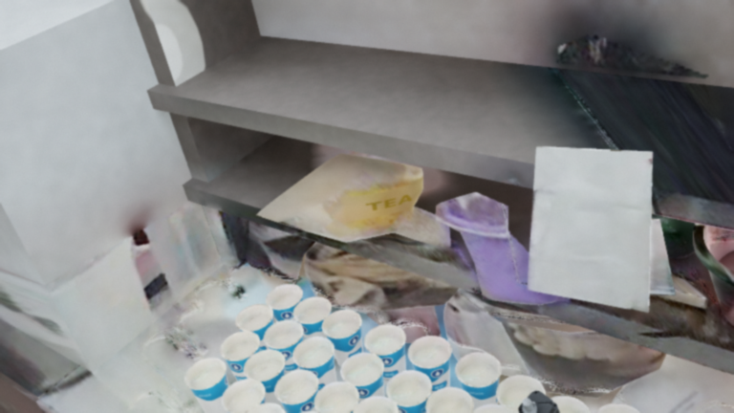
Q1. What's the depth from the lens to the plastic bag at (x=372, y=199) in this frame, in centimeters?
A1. About 116.1cm

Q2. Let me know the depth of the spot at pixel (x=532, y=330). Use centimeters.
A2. About 115.3cm

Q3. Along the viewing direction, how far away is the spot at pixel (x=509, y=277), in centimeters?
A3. About 103.0cm

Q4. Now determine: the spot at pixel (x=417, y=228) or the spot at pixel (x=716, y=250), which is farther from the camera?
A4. The spot at pixel (x=417, y=228)

